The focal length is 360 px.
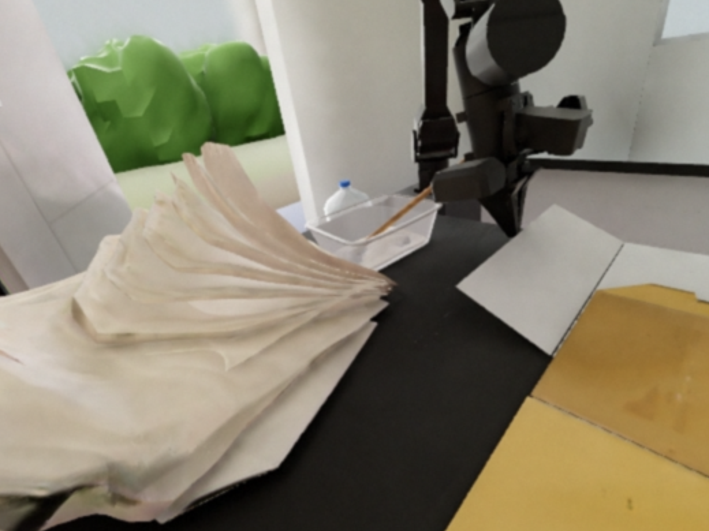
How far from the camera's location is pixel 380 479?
0.692 ft

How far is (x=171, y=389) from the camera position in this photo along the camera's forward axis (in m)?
0.222

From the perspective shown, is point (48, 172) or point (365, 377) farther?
point (48, 172)

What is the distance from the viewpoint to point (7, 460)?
0.164 metres

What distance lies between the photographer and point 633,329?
0.907ft

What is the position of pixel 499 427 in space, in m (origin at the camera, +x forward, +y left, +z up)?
(0.226, -0.097, -0.109)

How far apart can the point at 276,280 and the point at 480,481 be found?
203 millimetres

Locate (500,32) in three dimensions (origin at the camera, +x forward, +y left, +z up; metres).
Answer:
(0.252, -0.105, 0.165)

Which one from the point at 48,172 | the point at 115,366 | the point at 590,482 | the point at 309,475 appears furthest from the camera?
the point at 48,172

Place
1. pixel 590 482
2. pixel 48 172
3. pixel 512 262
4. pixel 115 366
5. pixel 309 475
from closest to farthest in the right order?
pixel 590 482, pixel 309 475, pixel 115 366, pixel 512 262, pixel 48 172

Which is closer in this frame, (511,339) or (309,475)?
(309,475)

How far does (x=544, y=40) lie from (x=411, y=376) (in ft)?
0.880

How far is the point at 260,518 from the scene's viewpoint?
0.205m

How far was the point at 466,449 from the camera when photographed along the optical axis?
21.7 centimetres

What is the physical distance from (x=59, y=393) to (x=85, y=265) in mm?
1211

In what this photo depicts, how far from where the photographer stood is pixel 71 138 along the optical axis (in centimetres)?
136.6

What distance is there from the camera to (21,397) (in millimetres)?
178

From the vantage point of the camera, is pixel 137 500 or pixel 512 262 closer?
pixel 137 500

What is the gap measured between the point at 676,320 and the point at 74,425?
41.7 centimetres

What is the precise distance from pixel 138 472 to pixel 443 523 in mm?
162

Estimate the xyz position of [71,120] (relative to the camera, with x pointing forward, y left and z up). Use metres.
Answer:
(1.410, 1.013, 0.518)

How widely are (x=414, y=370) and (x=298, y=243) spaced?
0.487ft

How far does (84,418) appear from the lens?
0.612ft
